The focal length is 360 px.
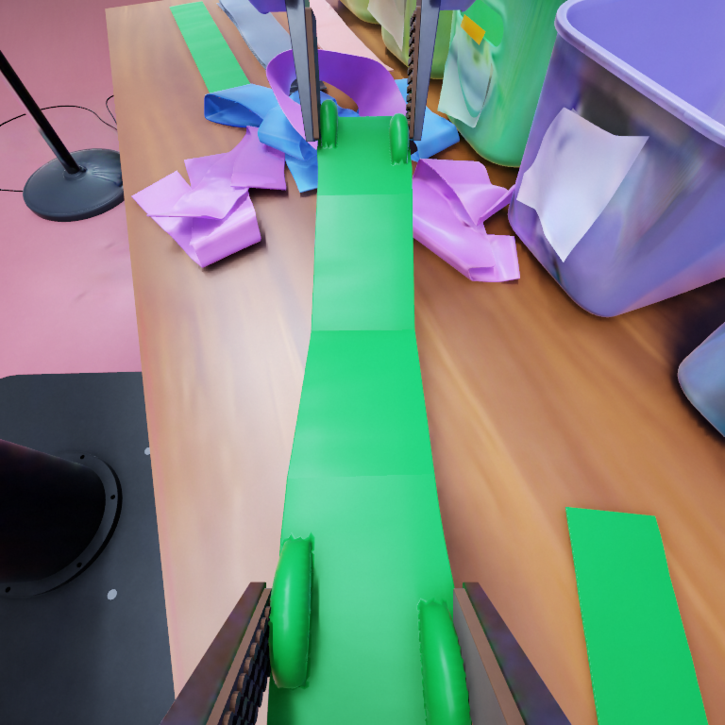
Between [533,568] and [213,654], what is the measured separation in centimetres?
18.1

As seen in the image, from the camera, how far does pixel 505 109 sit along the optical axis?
1.006 feet

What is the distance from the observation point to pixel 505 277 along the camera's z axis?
288 millimetres

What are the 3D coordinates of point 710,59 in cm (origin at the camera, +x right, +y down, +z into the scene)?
(27.4, -23.9, 28.3)

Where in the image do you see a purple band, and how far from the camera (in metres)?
[252,156], 0.355 metres

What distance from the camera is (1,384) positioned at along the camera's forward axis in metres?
0.634

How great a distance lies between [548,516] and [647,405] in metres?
0.107

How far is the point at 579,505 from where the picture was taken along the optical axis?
0.211 meters

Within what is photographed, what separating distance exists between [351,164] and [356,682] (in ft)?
0.726

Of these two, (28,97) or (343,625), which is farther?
(28,97)

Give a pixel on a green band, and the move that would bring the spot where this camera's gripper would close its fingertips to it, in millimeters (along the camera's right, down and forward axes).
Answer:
(328, 641), offset (-10, 5, -2)

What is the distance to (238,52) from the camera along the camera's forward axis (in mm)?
475

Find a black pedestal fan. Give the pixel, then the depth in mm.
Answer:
(59,182), 1399 mm

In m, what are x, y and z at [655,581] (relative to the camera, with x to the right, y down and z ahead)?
(0.156, 0.116, 0.191)

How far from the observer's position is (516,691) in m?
0.067

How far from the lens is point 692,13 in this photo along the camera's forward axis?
0.815ft

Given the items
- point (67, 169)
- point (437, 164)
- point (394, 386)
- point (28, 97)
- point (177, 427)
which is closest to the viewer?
point (394, 386)

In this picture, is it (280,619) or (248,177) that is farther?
(248,177)

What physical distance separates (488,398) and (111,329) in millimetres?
1259

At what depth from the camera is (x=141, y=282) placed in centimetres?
29.1
